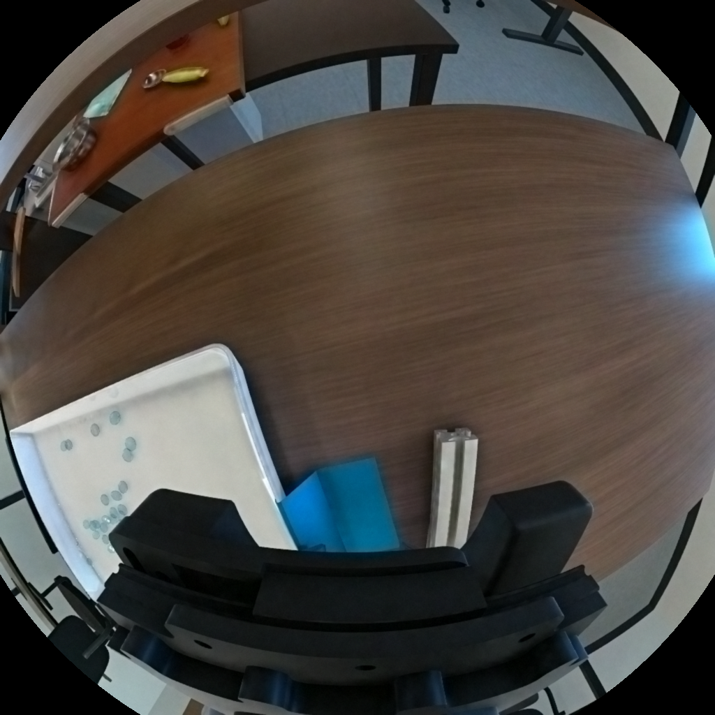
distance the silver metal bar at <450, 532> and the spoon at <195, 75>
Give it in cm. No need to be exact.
I get 53 cm.

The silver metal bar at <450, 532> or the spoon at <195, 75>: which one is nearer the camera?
The silver metal bar is the nearer one.

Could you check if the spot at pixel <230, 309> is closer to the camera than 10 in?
yes

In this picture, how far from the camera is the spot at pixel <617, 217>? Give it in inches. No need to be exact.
Depth: 5 in.

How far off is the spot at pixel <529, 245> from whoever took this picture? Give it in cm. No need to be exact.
Close to 14 cm.

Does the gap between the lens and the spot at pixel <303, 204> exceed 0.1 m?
yes

